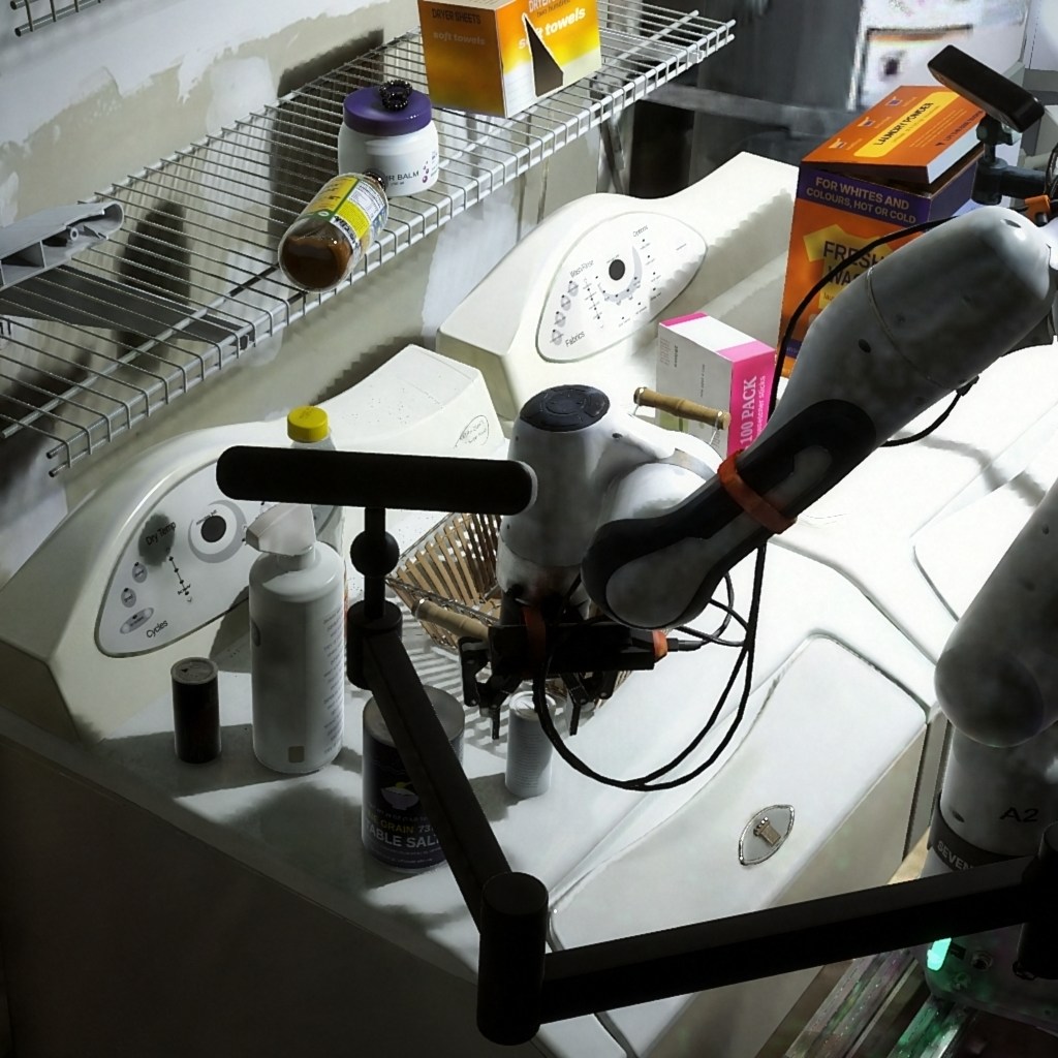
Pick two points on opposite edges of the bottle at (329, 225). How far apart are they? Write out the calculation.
True size ~ 7.0 cm
Edges: (305, 206), (364, 253)
Size in the image = sqrt((364 - 305)**2 + (253 - 206)**2) = 75 px
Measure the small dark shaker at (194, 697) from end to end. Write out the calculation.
True size ~ 9.7 cm
Edges: (193, 657), (198, 763)
Size in the image = sqrt((198 - 193)**2 + (763 - 657)**2) = 106 px
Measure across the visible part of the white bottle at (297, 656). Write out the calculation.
True size ~ 8.1 cm
Edges: (251, 656), (344, 656)
Size in the image = 344 - 251 = 93 px
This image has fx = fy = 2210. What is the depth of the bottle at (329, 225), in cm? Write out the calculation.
Depth = focal length * true size / size in the image = 2210 * 7.0 / 75 = 206.3 cm
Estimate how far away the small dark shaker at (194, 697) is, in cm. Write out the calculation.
Depth = focal length * true size / size in the image = 2210 * 9.7 / 106 = 202.2 cm
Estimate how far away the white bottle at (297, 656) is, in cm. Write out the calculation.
Depth = focal length * true size / size in the image = 2210 * 8.1 / 93 = 192.5 cm
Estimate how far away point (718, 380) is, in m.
2.353
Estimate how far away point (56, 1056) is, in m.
2.250
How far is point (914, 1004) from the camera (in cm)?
196.2
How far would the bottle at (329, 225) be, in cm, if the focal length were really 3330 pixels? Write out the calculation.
Depth = focal length * true size / size in the image = 3330 * 7.0 / 75 = 310.8 cm
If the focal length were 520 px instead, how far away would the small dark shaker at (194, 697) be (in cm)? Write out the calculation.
Depth = focal length * true size / size in the image = 520 * 9.7 / 106 = 47.6 cm
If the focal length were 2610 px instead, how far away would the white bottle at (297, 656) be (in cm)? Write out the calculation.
Depth = focal length * true size / size in the image = 2610 * 8.1 / 93 = 227.3 cm
